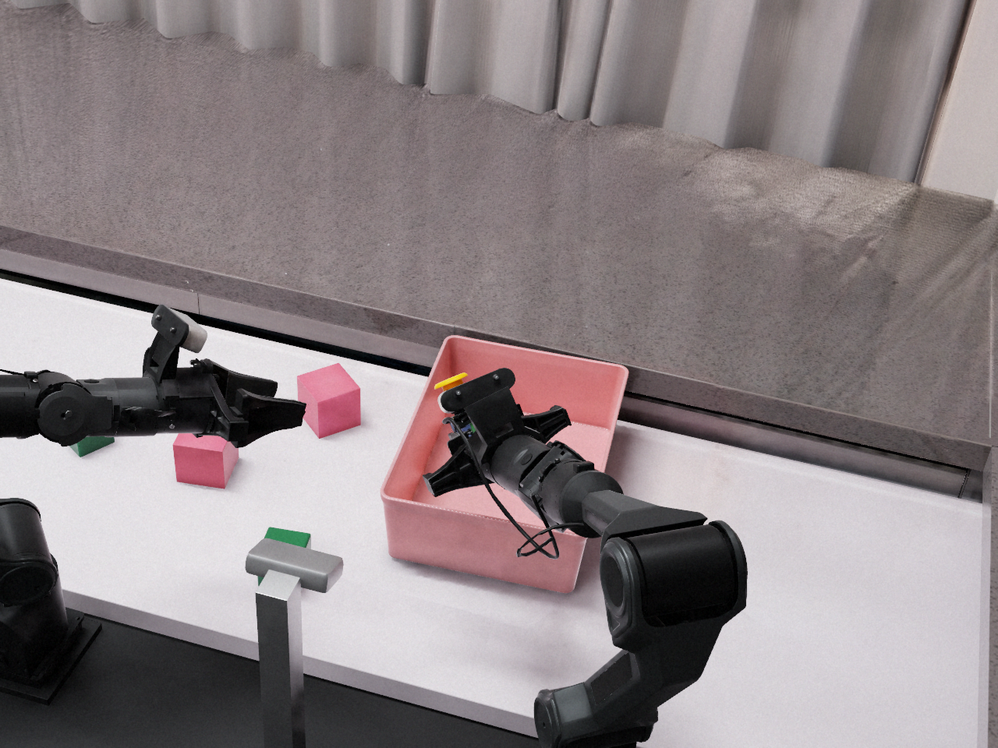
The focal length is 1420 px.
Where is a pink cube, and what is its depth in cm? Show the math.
Location: (320, 386)
Endpoints: (320, 368), (340, 431)
Span in the image = sqrt((340 - 320)^2 + (431 - 368)^2) = 66 px
Real span ≈ 8.3 cm
Depth = focal length * real span / span in the image = 1420 * 8.3 / 66 = 178.6 cm
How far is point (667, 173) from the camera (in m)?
2.18
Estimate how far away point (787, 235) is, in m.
2.05
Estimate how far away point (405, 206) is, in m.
2.05
